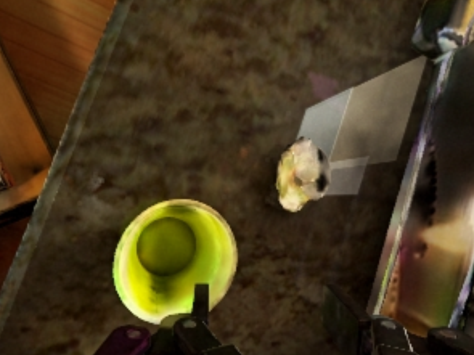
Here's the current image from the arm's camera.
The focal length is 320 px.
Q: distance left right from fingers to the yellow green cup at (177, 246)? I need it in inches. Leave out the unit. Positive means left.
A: 2.2
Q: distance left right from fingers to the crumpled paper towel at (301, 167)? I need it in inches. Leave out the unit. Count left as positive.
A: -2.2
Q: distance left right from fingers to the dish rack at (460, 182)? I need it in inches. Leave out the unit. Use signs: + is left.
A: -7.5
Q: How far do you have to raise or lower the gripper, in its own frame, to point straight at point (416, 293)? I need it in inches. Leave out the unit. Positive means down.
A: 1.8
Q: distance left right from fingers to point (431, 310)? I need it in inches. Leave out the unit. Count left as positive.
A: -6.2
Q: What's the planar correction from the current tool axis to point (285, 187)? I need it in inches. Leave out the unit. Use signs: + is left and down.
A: -1.8, -1.7
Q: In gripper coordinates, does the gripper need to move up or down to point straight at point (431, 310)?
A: down
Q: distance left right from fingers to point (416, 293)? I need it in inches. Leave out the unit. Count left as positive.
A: -6.1
